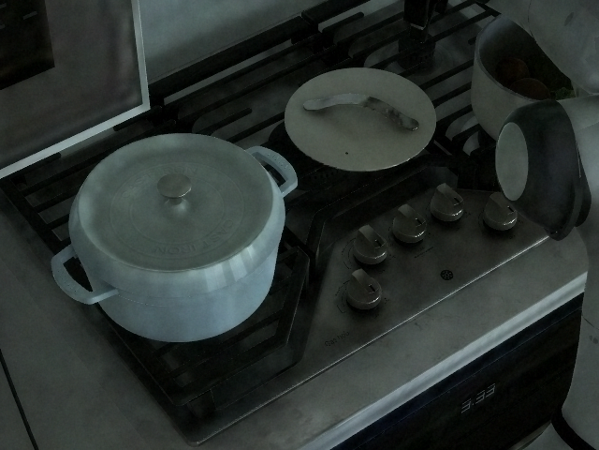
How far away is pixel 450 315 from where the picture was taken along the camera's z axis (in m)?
1.634

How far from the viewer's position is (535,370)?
178.7cm

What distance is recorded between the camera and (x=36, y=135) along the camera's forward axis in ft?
3.495

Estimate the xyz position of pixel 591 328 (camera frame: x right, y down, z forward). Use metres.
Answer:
(0.249, 0.088, 1.155)

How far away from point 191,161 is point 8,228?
0.989 feet

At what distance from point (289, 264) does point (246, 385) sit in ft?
0.535

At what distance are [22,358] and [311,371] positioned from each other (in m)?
0.338

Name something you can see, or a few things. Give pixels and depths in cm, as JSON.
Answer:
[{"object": "hob grate", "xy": [296, 282], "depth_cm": 160.7}, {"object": "stove knob", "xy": [448, 210], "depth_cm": 170.3}, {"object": "light blue large pot", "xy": [142, 317], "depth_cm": 149.7}]

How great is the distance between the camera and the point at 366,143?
5.778 ft

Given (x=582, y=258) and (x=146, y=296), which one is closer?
(x=146, y=296)

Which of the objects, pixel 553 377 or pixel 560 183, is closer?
pixel 560 183

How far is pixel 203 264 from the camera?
1.465 m

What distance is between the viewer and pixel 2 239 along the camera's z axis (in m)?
1.722

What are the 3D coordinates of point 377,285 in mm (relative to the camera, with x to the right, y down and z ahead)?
(93, 72, 1623)

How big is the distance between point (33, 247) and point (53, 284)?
0.208 feet

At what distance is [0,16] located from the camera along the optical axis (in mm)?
970

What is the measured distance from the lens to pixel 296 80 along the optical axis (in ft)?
6.432

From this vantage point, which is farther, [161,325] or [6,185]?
[6,185]
